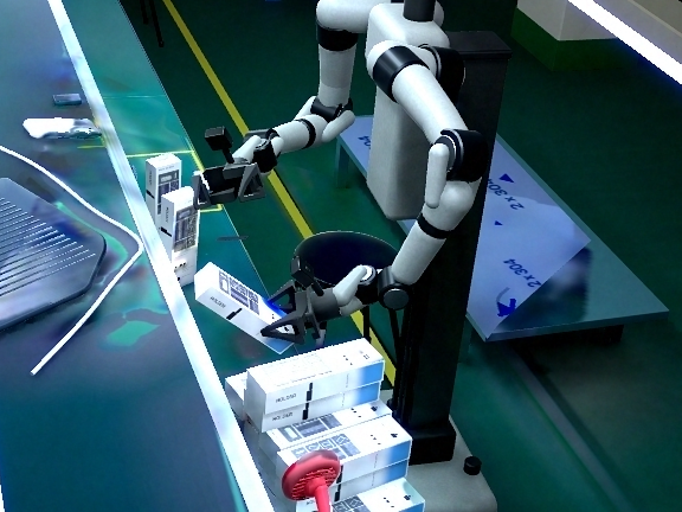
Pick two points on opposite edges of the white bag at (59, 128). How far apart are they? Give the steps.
Physical size ≈ 13.4 cm
Endpoints: (26, 128), (97, 128)
Size in the image = 97 - 26 = 71 px
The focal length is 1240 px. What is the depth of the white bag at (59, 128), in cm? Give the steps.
Distance = focal length · physical size / size in the image = 1240 · 13.4 / 71 = 234.0 cm
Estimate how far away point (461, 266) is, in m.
2.68
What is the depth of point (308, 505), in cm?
184.9
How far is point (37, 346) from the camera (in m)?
1.77
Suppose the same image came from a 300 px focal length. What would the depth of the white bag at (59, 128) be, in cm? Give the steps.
Distance = focal length · physical size / size in the image = 300 · 13.4 / 71 = 56.6 cm
